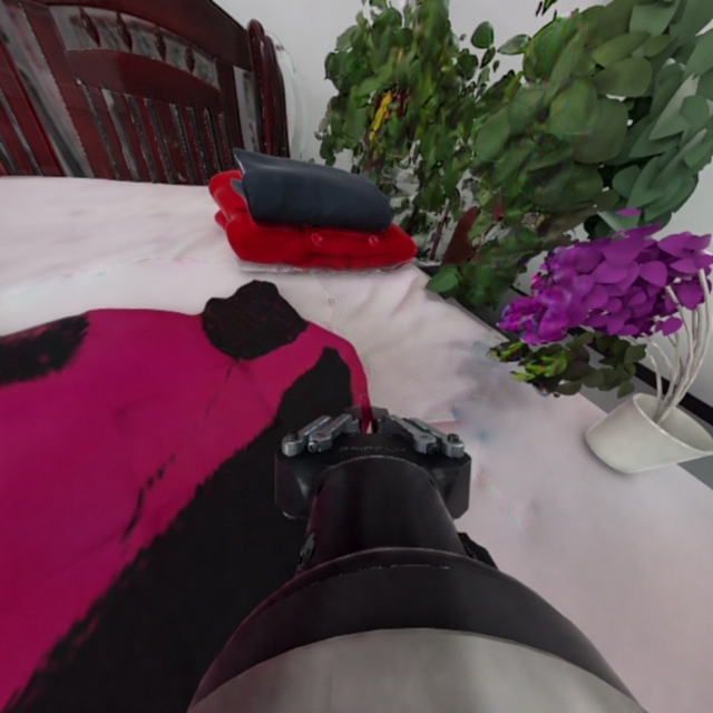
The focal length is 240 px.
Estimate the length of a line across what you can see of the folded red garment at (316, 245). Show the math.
Actual size ≈ 40.1 cm
Edge pixels: (217, 212), (390, 270)
Size in pixels = sqrt((390 - 217)^2 + (270 - 212)^2) = 182 px
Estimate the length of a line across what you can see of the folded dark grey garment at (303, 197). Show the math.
Actual size ≈ 30.9 cm
Edge pixels: (230, 184), (390, 214)
Size in pixels = sqrt((390 - 230)^2 + (214 - 184)^2) = 163 px
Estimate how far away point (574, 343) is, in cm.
25.4
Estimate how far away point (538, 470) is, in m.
0.31
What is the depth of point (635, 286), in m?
0.25
